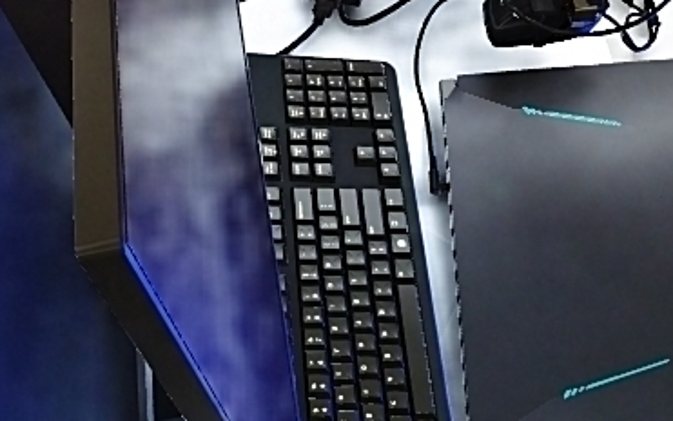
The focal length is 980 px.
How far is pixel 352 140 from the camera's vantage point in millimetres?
855

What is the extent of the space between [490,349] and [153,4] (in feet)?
1.391

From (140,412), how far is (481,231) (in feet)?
1.070

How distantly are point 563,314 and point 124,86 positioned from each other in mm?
502

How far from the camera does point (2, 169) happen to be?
644mm

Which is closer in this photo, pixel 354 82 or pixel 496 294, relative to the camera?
pixel 496 294

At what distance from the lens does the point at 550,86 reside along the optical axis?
2.787 feet

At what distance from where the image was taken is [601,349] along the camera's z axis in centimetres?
70.3

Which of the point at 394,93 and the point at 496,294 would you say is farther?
the point at 394,93

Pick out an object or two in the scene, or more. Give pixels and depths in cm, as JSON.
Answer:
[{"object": "black laptop", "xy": [604, 220], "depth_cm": 76.5}, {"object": "black computer monitor", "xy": [202, 309], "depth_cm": 34.3}]

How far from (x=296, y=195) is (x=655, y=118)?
306 millimetres

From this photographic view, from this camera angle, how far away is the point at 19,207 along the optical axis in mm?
658

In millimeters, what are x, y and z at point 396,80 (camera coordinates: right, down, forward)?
(56, -120, 910)

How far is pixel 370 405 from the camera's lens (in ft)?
2.305

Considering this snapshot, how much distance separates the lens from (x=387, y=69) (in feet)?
2.997

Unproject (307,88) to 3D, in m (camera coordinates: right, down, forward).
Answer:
(-0.026, -0.109, 0.879)

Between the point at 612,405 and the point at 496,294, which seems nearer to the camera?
the point at 612,405

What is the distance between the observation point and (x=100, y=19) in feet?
0.983
